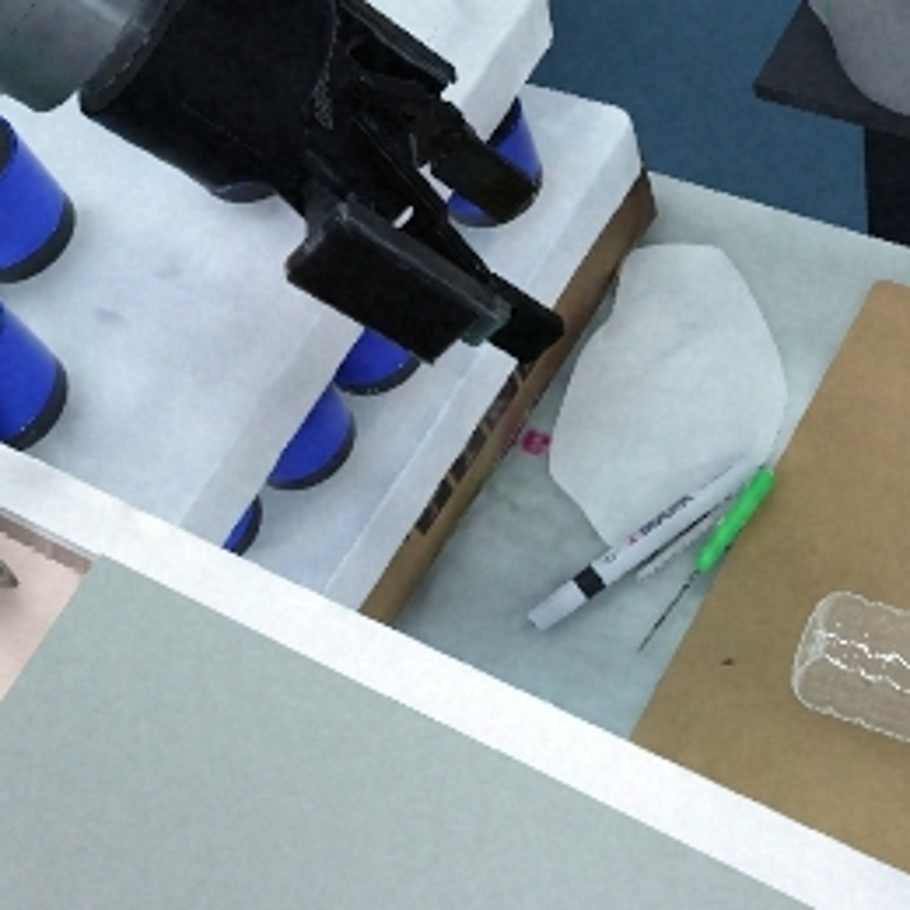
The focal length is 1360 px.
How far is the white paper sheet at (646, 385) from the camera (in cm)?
77.5
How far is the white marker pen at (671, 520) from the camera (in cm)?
73.1
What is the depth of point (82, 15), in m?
0.367
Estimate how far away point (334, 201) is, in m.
0.423
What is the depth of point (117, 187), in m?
0.652
